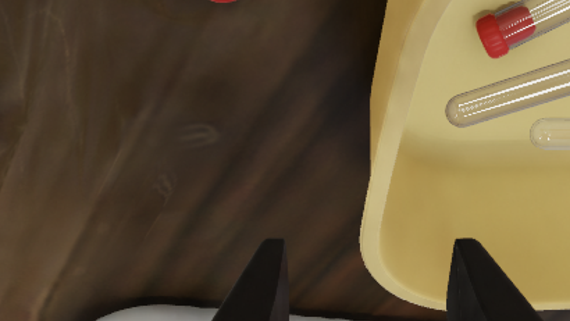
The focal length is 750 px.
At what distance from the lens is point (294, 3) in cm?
22.2

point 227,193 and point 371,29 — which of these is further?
point 227,193

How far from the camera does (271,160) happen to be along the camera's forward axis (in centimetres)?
27.6

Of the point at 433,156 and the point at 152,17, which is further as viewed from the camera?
the point at 433,156

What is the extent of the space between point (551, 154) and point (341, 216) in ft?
0.285

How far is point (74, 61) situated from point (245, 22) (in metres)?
0.054

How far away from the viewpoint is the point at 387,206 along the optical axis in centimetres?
23.5

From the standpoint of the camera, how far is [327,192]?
0.293m

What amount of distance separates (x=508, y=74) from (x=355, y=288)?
0.144 meters

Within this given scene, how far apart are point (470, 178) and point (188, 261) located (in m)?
0.127

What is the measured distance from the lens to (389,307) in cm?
37.0

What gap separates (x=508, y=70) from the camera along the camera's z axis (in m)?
0.246

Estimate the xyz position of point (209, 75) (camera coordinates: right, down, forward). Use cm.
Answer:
(-2.4, -2.7, 24.2)

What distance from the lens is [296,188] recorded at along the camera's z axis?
0.290 metres

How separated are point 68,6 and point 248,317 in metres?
0.158

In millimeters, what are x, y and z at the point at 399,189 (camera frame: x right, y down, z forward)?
(39, 10, 249)

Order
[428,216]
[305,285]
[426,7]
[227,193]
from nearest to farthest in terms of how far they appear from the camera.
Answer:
[426,7] → [428,216] → [227,193] → [305,285]

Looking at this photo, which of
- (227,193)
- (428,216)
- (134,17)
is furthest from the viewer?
(227,193)

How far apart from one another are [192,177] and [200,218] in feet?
0.087

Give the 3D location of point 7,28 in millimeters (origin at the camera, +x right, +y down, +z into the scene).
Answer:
(-79, -38, 223)

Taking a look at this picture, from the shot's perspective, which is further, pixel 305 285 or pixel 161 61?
pixel 305 285

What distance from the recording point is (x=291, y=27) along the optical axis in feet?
0.751

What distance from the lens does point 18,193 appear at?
0.917 ft
